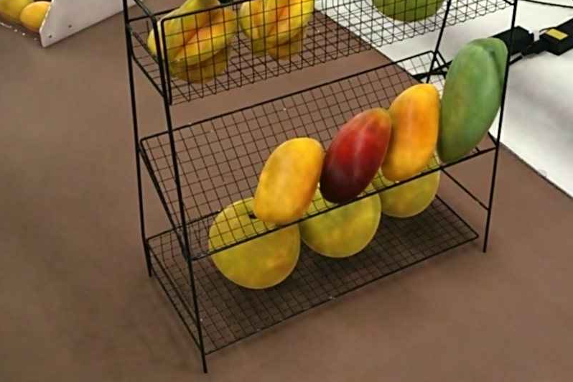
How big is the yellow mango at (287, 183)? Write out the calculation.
True size: about 10.3 cm
Edge pixels: (276, 223), (301, 137)
Apparent size = sqrt((301 - 276)^2 + (223 - 137)^2) = 90 px
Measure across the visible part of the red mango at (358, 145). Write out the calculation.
True size: about 12.1 cm
Edge pixels: (331, 203), (378, 107)
Apparent size = sqrt((378 - 331)^2 + (203 - 107)^2) = 107 px
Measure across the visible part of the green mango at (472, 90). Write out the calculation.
True size: about 14.0 cm
Edge pixels: (463, 157), (480, 38)
Apparent size = sqrt((480 - 463)^2 + (157 - 38)^2) = 120 px
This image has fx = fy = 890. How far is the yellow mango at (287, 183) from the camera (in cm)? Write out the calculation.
Distance from the camera = focal length * true size / apparent size = 890 * 10.3 / 90 = 101.9 cm
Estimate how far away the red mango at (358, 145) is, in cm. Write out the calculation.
Distance from the camera = focal length * true size / apparent size = 890 * 12.1 / 107 = 100.6 cm
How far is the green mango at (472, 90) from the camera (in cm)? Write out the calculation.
Distance from the camera = focal length * true size / apparent size = 890 * 14.0 / 120 = 103.8 cm
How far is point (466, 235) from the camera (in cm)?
119.5
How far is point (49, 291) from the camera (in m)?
1.112
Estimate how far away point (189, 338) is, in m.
1.050
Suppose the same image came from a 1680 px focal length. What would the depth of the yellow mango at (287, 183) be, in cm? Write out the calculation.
Distance from the camera = focal length * true size / apparent size = 1680 * 10.3 / 90 = 192.3 cm
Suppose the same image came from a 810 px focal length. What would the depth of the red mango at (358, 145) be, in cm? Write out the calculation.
Distance from the camera = focal length * true size / apparent size = 810 * 12.1 / 107 = 91.6 cm
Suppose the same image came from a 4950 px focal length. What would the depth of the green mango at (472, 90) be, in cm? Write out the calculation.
Distance from the camera = focal length * true size / apparent size = 4950 * 14.0 / 120 = 577.5 cm
